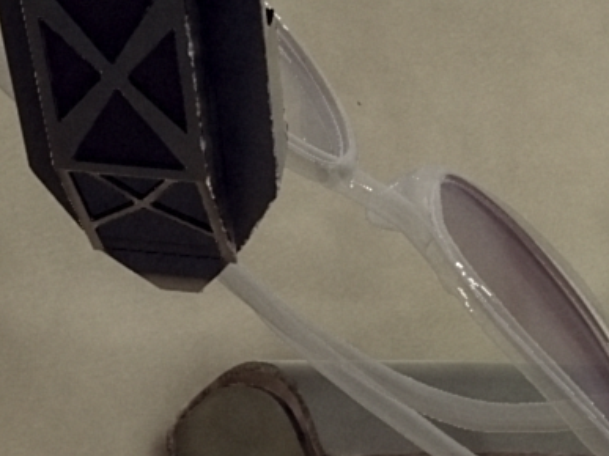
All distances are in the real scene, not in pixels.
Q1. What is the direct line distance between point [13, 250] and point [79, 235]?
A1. 1.3 cm

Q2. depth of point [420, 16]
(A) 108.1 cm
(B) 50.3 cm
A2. B

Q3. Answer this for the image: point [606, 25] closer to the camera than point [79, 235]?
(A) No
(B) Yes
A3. A

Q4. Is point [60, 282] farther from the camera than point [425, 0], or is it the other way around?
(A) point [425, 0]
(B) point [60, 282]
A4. A

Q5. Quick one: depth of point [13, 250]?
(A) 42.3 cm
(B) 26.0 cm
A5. A

